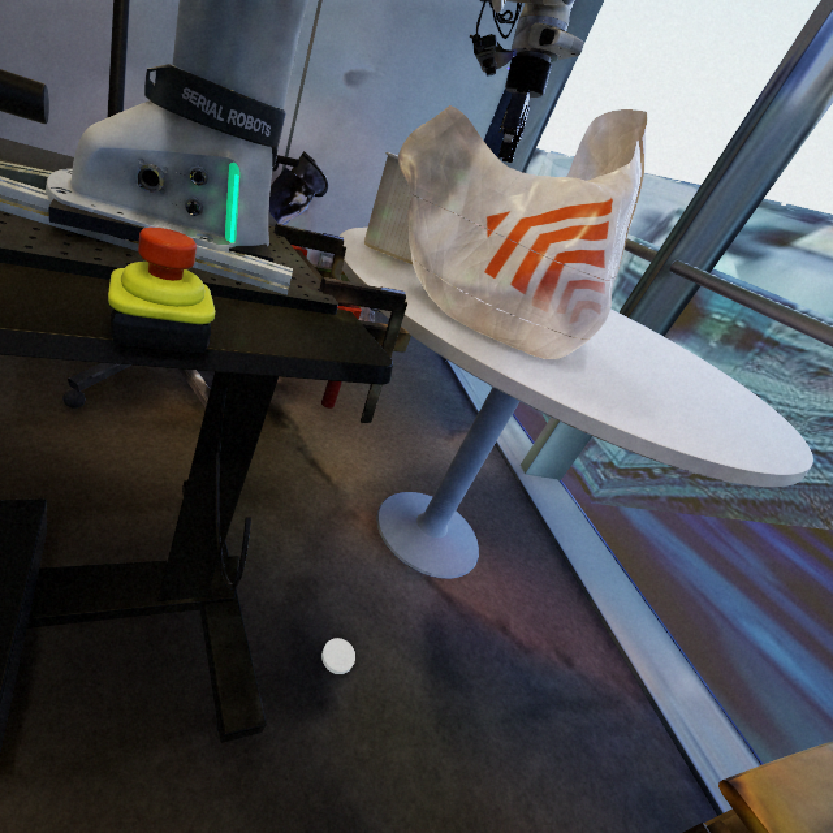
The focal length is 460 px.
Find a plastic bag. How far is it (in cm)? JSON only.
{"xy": [488, 241], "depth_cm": 64.7}
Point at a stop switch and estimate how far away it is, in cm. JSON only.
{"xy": [151, 319], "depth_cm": 33.1}
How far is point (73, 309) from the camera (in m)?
0.359
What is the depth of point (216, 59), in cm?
41.5
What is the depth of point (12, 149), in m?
0.660
